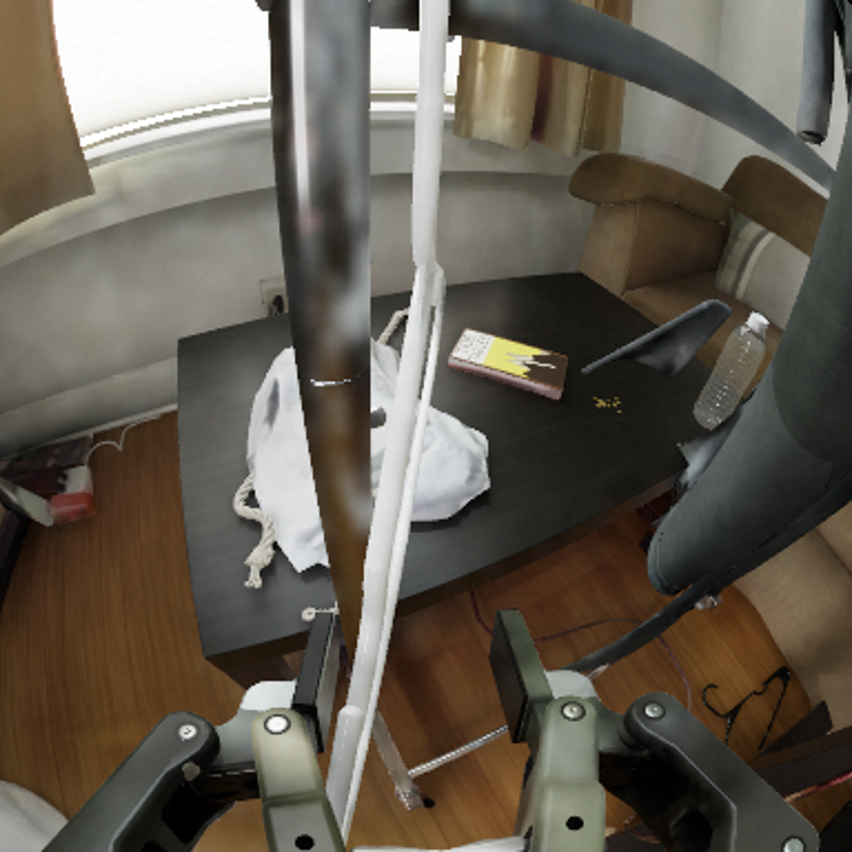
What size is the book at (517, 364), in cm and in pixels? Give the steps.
Actual size ≈ 17.2 cm
Edge pixels: (455, 346), (565, 379)
Size in the image = √((565 − 455)² + (379 − 346)²) = 115 px
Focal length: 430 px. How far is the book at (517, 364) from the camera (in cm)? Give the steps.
Depth = focal length × actual size / size in the image = 430 × 17.2 / 115 = 64.3 cm
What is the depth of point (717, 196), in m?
0.918
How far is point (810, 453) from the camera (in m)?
0.110
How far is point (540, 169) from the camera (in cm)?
107.2
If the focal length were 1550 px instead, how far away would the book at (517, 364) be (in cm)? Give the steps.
Depth = focal length × actual size / size in the image = 1550 × 17.2 / 115 = 231.8 cm
